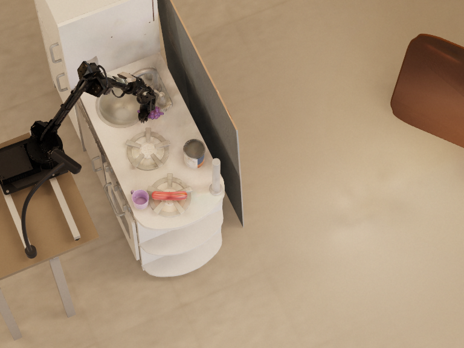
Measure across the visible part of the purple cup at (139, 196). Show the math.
True size ≈ 6.2 cm
Edges: (139, 189), (141, 209)
Size in pixels = √((141 − 139)² + (209 − 189)²) = 20 px
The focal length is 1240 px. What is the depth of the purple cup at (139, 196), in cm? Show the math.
Depth = focal length × true size ÷ size in pixels = 1240 × 6.2 ÷ 20 = 384.4 cm
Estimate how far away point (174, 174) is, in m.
3.819
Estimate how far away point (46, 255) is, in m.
3.599
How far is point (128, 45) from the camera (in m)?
3.858
